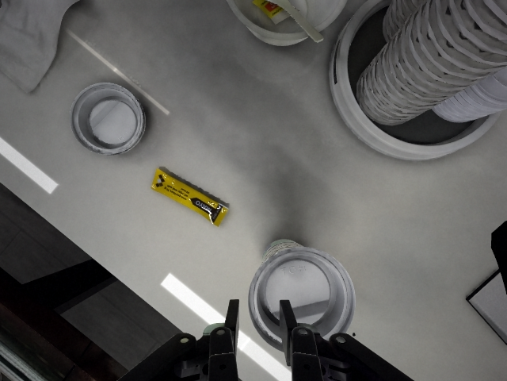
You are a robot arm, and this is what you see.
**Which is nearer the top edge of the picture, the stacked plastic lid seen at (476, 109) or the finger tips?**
the stacked plastic lid seen at (476, 109)

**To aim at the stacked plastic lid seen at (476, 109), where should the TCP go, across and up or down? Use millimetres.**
253 millimetres to the right and 185 millimetres up

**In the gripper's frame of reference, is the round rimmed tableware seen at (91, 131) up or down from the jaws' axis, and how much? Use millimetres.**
172 millimetres up

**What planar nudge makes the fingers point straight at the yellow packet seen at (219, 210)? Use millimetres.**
50 millimetres to the left and 65 millimetres up

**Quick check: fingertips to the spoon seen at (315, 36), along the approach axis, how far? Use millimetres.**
79 millimetres

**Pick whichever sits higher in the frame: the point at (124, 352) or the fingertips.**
the fingertips

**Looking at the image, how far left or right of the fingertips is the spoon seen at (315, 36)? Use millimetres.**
65 millimetres to the right

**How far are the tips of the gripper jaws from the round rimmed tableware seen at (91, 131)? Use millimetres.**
313 millimetres

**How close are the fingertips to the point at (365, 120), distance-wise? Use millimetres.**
252 millimetres

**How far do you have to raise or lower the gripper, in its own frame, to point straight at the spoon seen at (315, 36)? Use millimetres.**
262 millimetres up

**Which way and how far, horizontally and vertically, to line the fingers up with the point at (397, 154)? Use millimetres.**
184 millimetres to the right and 140 millimetres up

